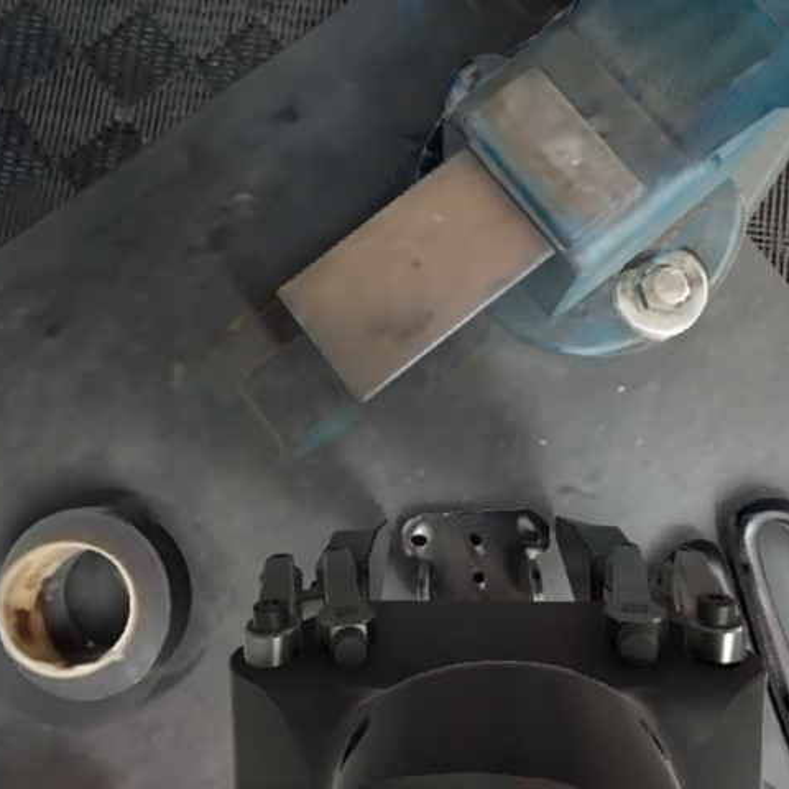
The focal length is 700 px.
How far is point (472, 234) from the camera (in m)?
0.189
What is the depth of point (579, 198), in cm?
18.1
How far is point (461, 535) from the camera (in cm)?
23.4
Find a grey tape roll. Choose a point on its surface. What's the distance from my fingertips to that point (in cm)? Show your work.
Where the fingertips would meet: pixel (471, 527), depth ≈ 23.7 cm
Grey tape roll: pixel (132, 548), depth ≈ 22.5 cm
Ahead = object depth - fingertip depth = 22.5 - 23.7 = -1.2 cm
Right of the fingertips ≈ -11.1 cm
Down from the fingertips ≈ 0.5 cm
Distance = √(ahead² + right² + down²) = √((-1.2)² + (-11.1)² + 0.5²) = 11.2 cm
